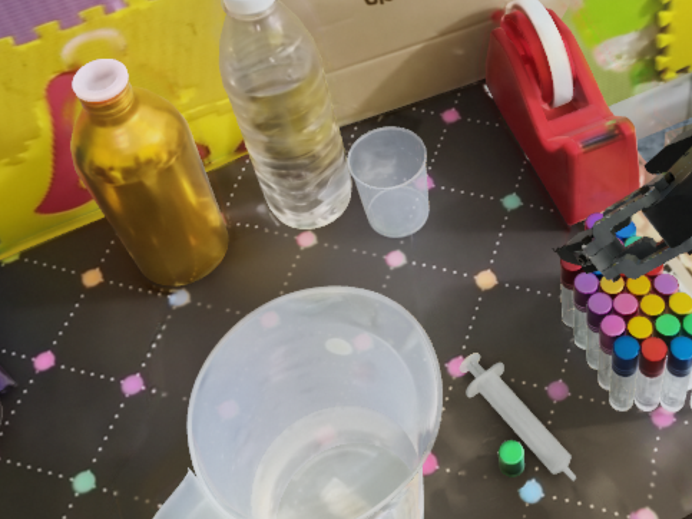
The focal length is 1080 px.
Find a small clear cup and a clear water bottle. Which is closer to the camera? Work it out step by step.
Small clear cup: at (399, 197), depth ≈ 76.6 cm
Clear water bottle: at (267, 56), depth ≈ 67.6 cm
Compare the depths: 67.6 < 76.6
Closer: clear water bottle
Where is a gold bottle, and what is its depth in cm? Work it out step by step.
Location: (133, 189)
Edges: (97, 203), (203, 164)
Apparent size = √((203 − 97)² + (203 − 164)²) = 113 px
Real size ≈ 7.3 cm
Distance = focal length × real size / apparent size = 1080 × 7.3 / 113 = 69.8 cm
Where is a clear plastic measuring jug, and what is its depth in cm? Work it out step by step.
Location: (343, 382)
Edges: (187, 434), (423, 510)
Apparent size = √((423 − 187)² + (510 − 434)²) = 248 px
Real size ≈ 14.4 cm
Distance = focal length × real size / apparent size = 1080 × 14.4 / 248 = 62.7 cm
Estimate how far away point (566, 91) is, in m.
0.80
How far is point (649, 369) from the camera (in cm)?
66.5
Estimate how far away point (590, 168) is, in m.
0.77
